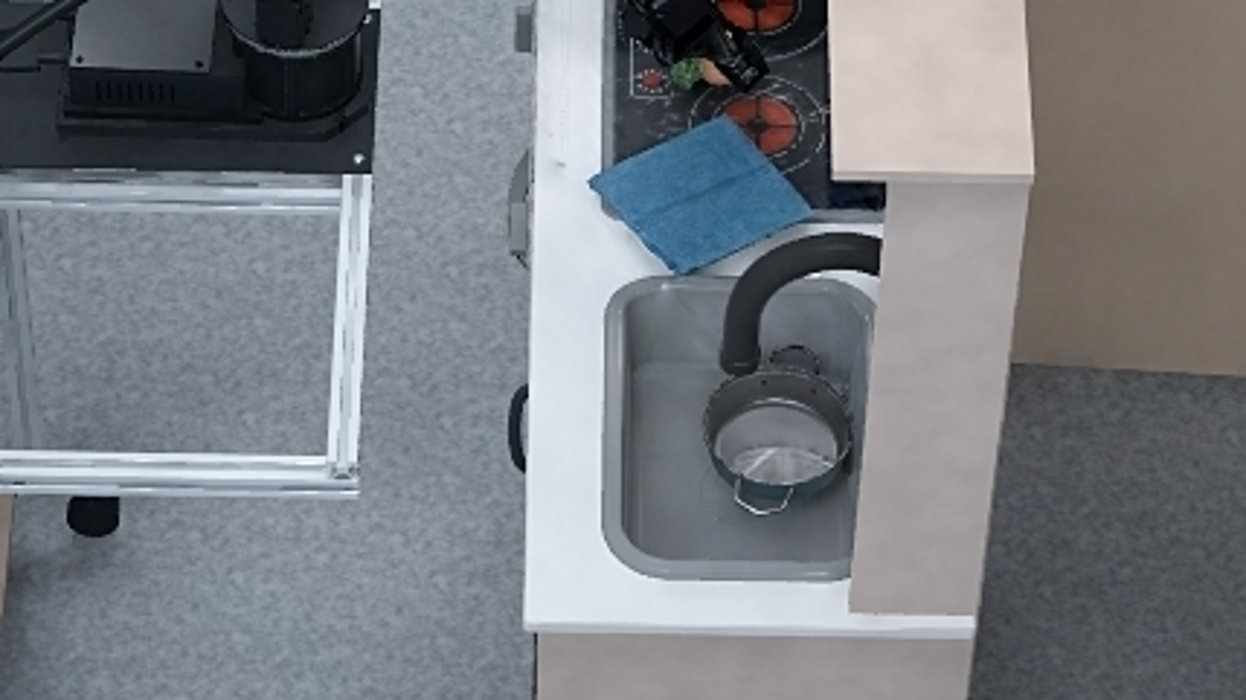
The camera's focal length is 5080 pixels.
Query: teleop here, will the blue folded cloth fit between the pads at 0.2 m open? (yes/no)
Result: Yes
